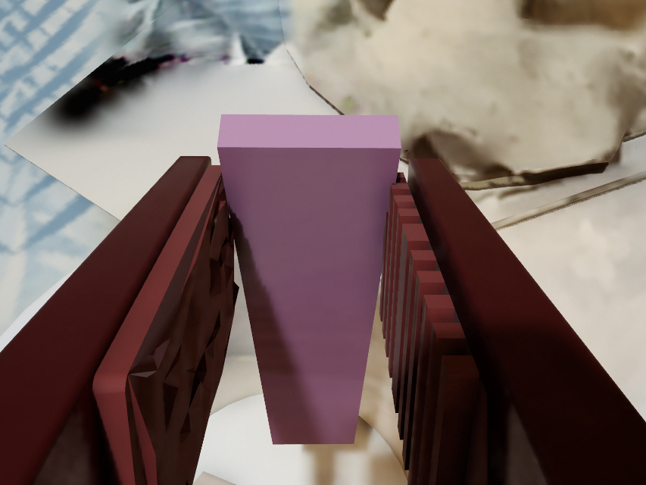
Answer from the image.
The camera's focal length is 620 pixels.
What's the range from the camera to pixel x=394, y=435? I need it in millimetres. Format: JSON
Answer: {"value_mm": 192}
Checking: how far is the purple rectangular block at x=326, y=226 from my camera right now? I need it in millimetres. Format: JSON
Answer: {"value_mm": 77}
I'd like the distance from the camera to pixel x=263, y=39. I need it in millimetres. Format: JSON
Answer: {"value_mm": 301}
Depth of pixel x=244, y=405 from the viewer? I need it in millimetres. Format: JSON
Answer: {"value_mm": 207}
Depth of pixel x=625, y=110 from the viewer? I need it in millimetres. Format: JSON
Answer: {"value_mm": 267}
distance pixel x=492, y=79 and the purple rectangular block at x=326, y=226
I need it in millimetres. Format: JSON
Answer: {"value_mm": 218}
